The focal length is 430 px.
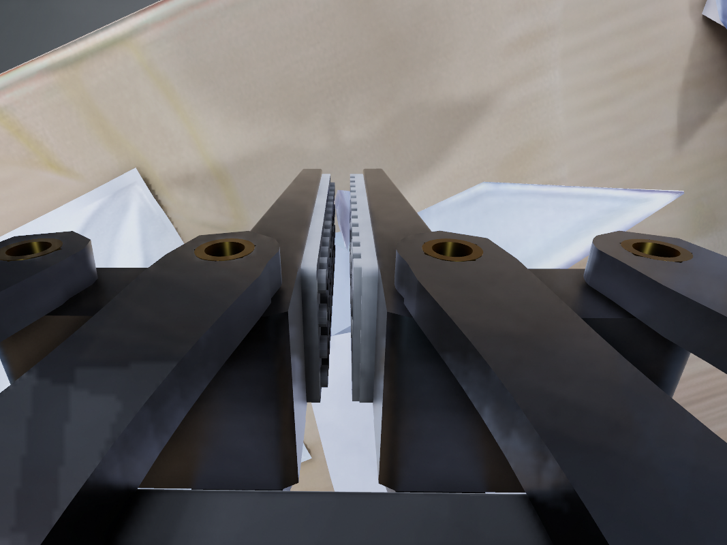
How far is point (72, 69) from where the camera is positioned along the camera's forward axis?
21.0cm

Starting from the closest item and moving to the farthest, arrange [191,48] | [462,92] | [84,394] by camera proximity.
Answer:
[84,394] < [191,48] < [462,92]

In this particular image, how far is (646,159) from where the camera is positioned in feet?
0.833

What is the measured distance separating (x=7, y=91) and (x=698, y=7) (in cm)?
35.5

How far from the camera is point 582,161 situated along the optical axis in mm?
250

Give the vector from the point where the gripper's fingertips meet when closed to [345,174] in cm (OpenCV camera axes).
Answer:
(-0.5, -4.2, 13.4)

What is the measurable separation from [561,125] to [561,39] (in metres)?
0.042

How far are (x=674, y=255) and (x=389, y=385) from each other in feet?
0.103

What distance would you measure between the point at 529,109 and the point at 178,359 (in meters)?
0.253

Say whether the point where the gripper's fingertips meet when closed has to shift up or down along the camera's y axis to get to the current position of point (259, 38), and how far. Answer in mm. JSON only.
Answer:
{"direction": "up", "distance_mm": 105}

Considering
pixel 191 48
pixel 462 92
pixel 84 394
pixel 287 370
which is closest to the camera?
pixel 84 394

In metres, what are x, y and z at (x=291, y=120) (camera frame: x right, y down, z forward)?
(-0.039, -0.080, 0.228)

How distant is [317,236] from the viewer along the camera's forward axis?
0.206 feet

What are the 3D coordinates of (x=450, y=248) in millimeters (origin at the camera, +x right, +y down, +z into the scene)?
(9, -2, 46)

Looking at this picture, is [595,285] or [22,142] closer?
[595,285]

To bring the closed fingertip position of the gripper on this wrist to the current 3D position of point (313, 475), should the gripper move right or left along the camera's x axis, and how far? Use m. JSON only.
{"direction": "left", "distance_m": 0.029}

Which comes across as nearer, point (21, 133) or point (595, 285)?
point (595, 285)

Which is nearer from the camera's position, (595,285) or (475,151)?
(595,285)

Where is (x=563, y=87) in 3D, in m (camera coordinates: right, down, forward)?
(0.106, -0.098, 0.238)

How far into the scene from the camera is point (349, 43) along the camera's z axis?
220 millimetres

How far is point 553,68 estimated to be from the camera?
23.5 cm

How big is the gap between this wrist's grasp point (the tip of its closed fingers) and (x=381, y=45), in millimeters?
158

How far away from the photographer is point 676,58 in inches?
9.44

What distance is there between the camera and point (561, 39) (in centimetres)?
23.1

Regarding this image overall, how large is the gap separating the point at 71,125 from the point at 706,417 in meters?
0.432

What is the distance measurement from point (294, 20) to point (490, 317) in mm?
228

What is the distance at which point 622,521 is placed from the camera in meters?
0.018
